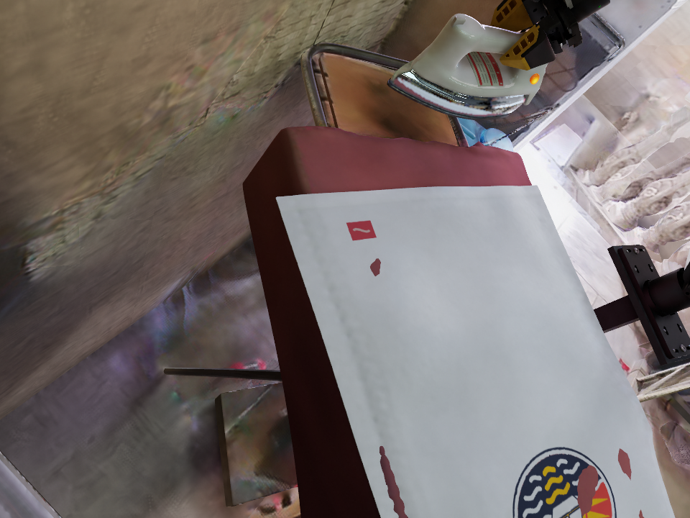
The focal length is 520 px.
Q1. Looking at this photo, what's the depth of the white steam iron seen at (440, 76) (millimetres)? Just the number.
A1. 685

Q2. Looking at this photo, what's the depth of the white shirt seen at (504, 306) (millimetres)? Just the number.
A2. 706

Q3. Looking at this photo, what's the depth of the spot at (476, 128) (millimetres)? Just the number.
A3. 1621

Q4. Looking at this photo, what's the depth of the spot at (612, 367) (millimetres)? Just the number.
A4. 774

